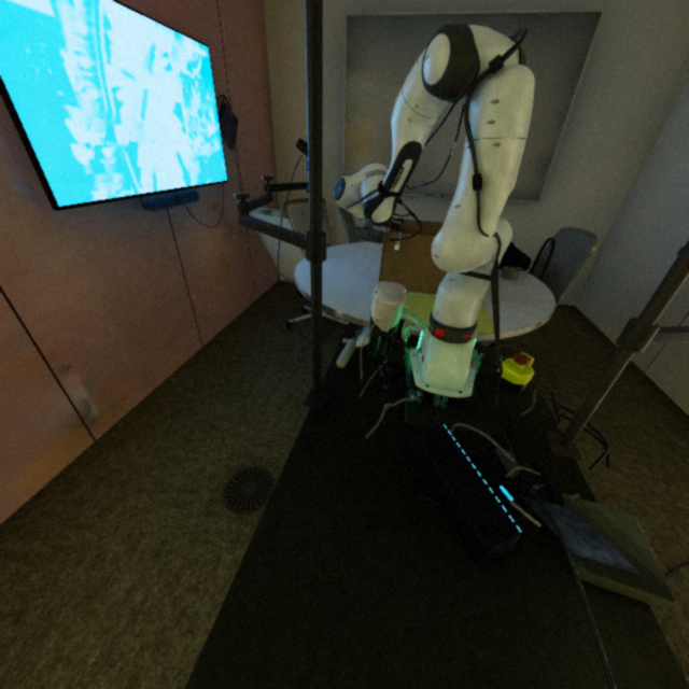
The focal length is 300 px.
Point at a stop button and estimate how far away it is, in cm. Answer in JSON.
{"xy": [516, 368], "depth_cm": 81.4}
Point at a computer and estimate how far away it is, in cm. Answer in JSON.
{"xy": [445, 460], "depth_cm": 56.1}
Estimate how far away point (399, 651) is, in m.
0.387
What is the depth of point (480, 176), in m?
0.560
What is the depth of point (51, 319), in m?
1.228
